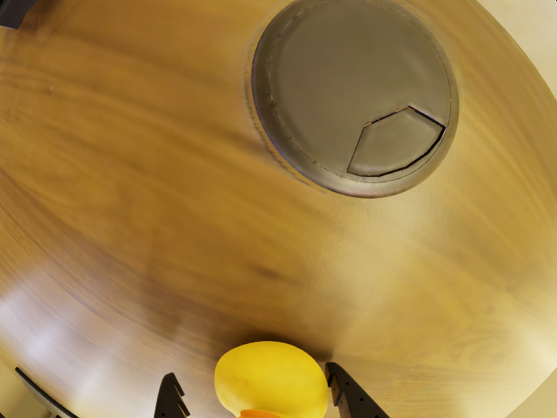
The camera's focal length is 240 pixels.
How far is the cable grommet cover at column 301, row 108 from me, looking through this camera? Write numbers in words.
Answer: Sixty-five millimetres.
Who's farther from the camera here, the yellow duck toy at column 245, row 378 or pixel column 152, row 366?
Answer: Pixel column 152, row 366.
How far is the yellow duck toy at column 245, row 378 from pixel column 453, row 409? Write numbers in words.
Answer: Two hundred seventeen millimetres.
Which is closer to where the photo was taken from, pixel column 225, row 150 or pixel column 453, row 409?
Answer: Pixel column 225, row 150.
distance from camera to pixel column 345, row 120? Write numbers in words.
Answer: Sixty-six millimetres.
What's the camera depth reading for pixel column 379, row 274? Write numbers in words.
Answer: Eighty-two millimetres.
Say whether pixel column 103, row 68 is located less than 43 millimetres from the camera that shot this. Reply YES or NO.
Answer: NO.
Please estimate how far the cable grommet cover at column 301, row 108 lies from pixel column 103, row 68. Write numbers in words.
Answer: Seventy-five millimetres.
